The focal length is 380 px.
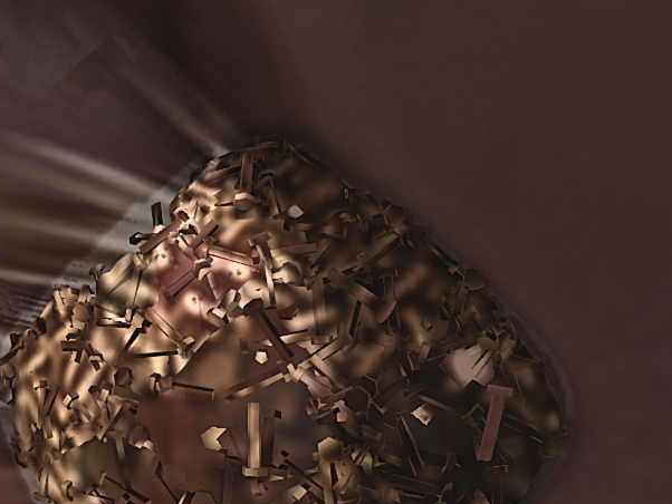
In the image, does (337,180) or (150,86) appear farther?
(337,180)

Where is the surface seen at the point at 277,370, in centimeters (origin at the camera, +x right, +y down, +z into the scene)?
(-1.1, 2.2, 6.7)

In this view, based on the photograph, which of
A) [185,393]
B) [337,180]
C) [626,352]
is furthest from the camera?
[337,180]

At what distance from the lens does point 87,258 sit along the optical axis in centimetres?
8.3

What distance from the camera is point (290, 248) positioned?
7.8 centimetres

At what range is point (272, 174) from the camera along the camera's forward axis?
87mm

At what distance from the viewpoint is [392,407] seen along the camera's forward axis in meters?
0.063

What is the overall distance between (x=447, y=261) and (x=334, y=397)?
0.118 ft

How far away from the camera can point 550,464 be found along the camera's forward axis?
5.9 centimetres

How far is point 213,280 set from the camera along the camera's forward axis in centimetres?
7.7

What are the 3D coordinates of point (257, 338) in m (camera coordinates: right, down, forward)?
(-0.015, 0.017, 0.070)

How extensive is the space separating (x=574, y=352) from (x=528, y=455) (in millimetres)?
22

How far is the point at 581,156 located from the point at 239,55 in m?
0.068

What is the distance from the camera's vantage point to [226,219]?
0.083 meters

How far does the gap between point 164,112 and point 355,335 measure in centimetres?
6.3

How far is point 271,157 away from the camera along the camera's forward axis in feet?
0.290

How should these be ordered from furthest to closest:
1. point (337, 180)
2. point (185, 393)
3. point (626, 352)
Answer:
1. point (337, 180)
2. point (185, 393)
3. point (626, 352)

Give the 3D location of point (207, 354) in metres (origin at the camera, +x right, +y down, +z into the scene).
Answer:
(-0.025, 0.020, 0.069)

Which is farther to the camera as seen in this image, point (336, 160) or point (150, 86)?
point (336, 160)

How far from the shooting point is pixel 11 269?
65 millimetres

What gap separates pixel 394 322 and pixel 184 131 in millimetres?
64

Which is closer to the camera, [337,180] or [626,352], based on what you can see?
[626,352]

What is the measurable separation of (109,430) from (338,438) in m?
0.048
